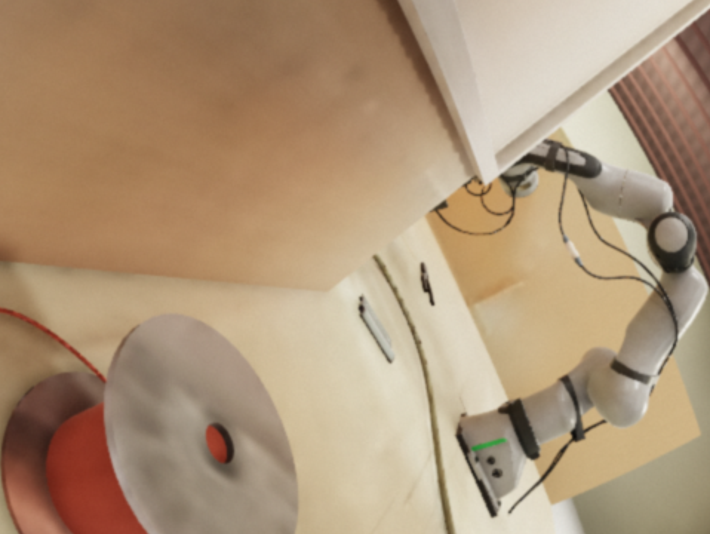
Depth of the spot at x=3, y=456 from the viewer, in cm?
17.1 centimetres
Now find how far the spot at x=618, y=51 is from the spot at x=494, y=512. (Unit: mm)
890 millimetres
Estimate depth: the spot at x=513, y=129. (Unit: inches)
22.1 inches
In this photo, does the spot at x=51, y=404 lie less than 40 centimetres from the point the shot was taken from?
yes
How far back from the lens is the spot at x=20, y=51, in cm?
13.8 centimetres
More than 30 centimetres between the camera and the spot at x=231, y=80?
no
